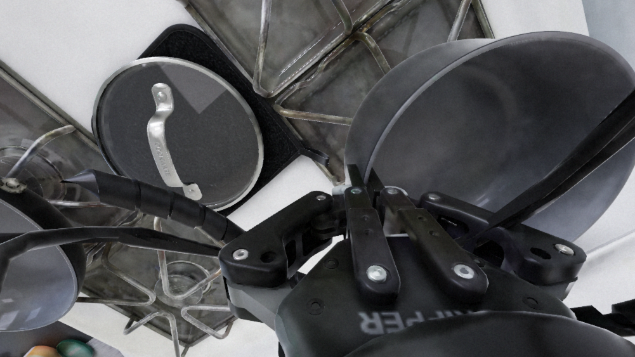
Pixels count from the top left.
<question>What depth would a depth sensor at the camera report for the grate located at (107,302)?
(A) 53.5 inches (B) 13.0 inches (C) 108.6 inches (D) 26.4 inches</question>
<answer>(B) 13.0 inches</answer>
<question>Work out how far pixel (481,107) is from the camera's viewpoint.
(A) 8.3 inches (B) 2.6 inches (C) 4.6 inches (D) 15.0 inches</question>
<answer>(A) 8.3 inches</answer>
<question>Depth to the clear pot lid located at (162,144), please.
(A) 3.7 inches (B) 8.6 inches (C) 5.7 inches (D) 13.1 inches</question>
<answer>(B) 8.6 inches</answer>
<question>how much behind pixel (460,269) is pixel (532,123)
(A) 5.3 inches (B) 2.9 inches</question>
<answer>(A) 5.3 inches</answer>
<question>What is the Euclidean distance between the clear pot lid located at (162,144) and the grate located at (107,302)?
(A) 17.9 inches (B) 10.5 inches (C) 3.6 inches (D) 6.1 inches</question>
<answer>(B) 10.5 inches</answer>
